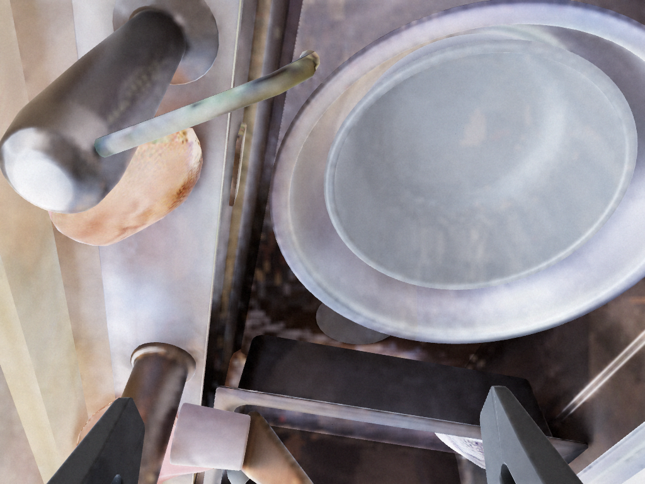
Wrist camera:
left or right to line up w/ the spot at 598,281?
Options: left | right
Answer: right
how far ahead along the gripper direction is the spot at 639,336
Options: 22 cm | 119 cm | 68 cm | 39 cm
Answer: 22 cm
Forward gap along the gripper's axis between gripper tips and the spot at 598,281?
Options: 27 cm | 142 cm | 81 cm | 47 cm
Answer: 27 cm
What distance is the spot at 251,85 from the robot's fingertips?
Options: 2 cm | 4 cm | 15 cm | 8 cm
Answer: 8 cm
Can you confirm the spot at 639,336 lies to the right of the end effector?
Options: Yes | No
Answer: Yes
